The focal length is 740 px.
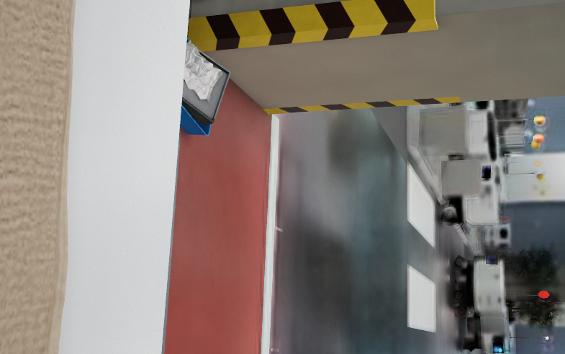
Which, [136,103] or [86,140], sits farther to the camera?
[136,103]

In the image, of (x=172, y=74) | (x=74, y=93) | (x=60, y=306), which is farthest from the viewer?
(x=172, y=74)

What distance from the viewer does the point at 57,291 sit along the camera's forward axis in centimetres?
39.3

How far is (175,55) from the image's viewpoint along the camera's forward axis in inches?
21.72

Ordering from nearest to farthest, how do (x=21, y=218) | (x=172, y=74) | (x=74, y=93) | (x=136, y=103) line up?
(x=21, y=218) → (x=74, y=93) → (x=136, y=103) → (x=172, y=74)

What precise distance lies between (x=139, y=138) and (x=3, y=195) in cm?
15.0

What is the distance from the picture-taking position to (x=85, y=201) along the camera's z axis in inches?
17.22

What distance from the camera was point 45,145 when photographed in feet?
1.256

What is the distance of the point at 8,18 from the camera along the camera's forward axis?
36.2 centimetres

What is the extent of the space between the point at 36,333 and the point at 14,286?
1.27 inches

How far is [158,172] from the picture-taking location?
20.54 inches

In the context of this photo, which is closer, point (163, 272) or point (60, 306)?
point (60, 306)

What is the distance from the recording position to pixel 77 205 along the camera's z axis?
43.0cm

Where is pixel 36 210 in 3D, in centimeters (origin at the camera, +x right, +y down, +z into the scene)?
(-12.5, 1.7, 37.7)

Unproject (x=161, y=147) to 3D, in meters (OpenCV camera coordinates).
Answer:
(-0.086, -0.021, 0.527)

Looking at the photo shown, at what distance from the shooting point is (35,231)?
0.375 m

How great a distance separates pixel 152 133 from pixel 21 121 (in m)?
0.151

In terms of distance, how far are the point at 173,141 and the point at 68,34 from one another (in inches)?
6.19

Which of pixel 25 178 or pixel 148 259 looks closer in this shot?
pixel 25 178

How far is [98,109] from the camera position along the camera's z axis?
45.3cm

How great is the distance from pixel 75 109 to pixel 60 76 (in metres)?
0.041

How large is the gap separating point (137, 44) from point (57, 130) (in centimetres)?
12.9

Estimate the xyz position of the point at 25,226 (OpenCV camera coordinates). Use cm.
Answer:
(-12.8, 2.5, 37.0)
